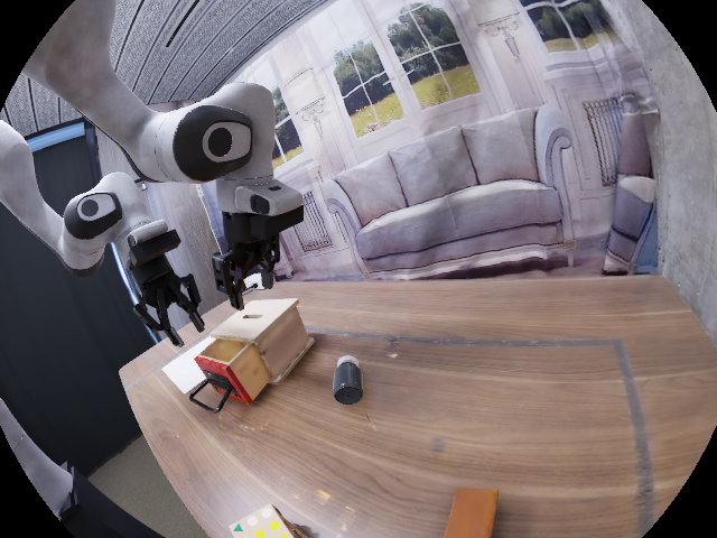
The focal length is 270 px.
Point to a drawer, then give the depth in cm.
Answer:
[231,376], 38.9 cm

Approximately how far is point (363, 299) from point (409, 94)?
537mm

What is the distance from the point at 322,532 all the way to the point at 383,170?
0.711 m

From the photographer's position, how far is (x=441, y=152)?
566 millimetres

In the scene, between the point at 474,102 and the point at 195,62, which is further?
the point at 195,62

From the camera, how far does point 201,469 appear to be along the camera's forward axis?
0.283 m

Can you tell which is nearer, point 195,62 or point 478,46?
point 478,46

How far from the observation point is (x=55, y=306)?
940 mm

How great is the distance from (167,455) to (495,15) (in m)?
1.121

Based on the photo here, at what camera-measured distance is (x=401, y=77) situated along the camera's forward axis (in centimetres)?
50.9

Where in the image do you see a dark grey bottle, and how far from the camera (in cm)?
(350, 380), 37.4 cm

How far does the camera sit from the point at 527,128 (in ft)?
1.496

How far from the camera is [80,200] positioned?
247 mm

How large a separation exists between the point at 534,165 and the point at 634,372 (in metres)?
0.461

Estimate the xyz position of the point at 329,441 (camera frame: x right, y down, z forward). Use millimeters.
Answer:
(-40, 239, 321)

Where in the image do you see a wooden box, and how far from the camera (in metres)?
[276, 318], 0.485 metres

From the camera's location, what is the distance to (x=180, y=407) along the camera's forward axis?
0.433 meters

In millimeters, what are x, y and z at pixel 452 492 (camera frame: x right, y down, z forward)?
(100, 240, 206)

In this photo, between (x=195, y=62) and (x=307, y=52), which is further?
(x=195, y=62)

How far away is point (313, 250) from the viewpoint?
0.916 metres
